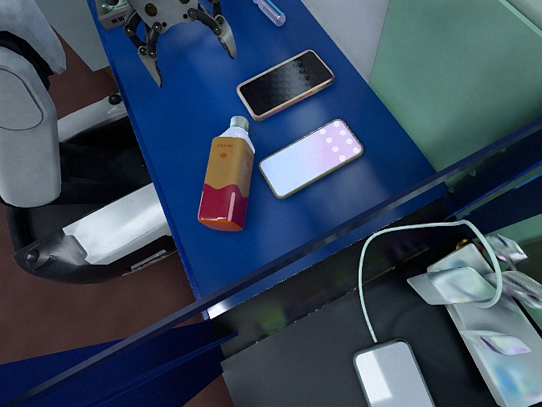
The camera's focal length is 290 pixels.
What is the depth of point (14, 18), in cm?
49.8
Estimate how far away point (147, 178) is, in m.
1.056
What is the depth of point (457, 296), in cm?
30.0
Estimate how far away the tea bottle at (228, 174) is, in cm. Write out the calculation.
Actual size: about 16.1 cm
Edge pixels: (219, 230), (236, 127)
Size in the image = sqrt((236 - 219)^2 + (230 - 127)^2) = 104 px
Depth = focal length * actual size / size in the image = 290 * 16.1 / 104 = 44.9 cm
